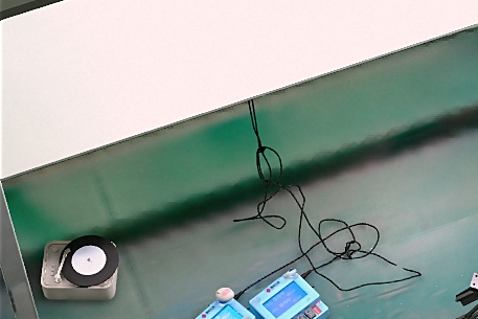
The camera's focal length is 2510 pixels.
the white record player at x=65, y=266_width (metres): 0.14
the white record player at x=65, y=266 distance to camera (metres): 4.40
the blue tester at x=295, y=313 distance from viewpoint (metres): 4.32
